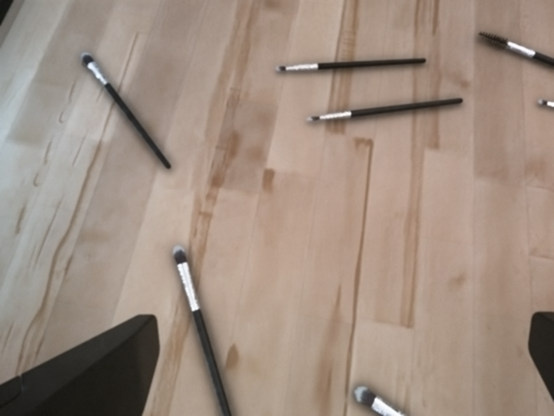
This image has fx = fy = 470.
- Please tell me whether the spot at (x=272, y=189) or the spot at (x=378, y=411) is farther from the camera.
- The spot at (x=272, y=189)
- What depth does the camera see the thin makeup brush at (x=375, y=64) at (centimetres)?
- 43.6 cm
- What is the direct line distance between the thin makeup brush at (x=375, y=64) and the spot at (x=477, y=379) (centimetres)?
- 28.1 cm
- Which of these is closer to the viewer: the spot at (x=411, y=150) or the spot at (x=477, y=379)?
- The spot at (x=477, y=379)
